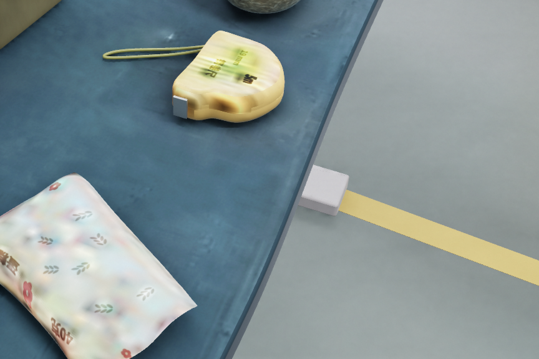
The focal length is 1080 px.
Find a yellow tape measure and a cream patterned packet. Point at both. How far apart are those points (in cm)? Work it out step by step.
Yellow tape measure: pixel (230, 60), depth: about 82.2 cm
Cream patterned packet: pixel (56, 241), depth: about 70.4 cm
Difference across the image: about 16.7 cm
Depth difference = 82.2 - 70.4 = 11.8 cm
Straight-line distance = sqrt(difference across the image^2 + depth difference^2) = sqrt(16.7^2 + 11.8^2) = 20.4 cm
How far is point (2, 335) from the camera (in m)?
0.692
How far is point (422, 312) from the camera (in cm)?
163.0
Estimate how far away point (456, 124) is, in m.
1.885
